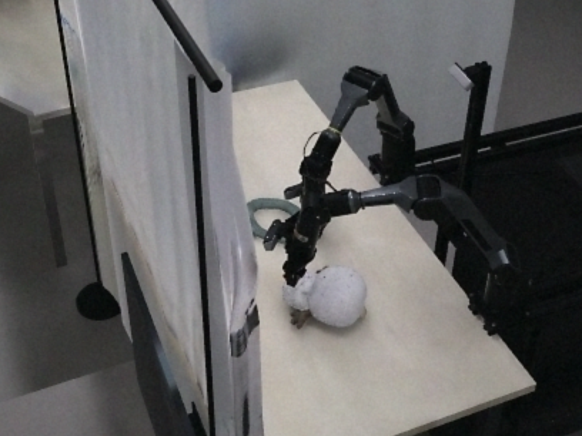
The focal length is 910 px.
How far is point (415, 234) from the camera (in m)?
2.493
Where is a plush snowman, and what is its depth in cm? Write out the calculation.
Position in the image: (324, 297)
Opposite edges: (288, 304), (367, 291)
Size in pixels = sqrt((367 - 288)^2 + (304 - 291)^2) = 80 px
Actual size ≈ 19.7 cm
Distance = focal length * actual size / size in pixels = 910 * 19.7 / 80 = 224.1 cm
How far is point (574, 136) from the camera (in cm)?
284.7
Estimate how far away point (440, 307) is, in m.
2.275
